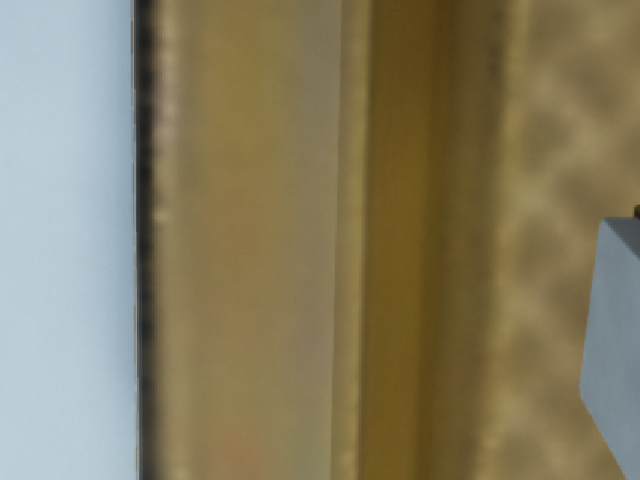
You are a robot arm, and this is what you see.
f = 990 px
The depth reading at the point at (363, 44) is 9.9 cm.
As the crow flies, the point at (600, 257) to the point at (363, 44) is 3.2 cm.
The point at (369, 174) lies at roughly 10.5 cm from the camera.
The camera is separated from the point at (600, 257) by 8.6 cm.
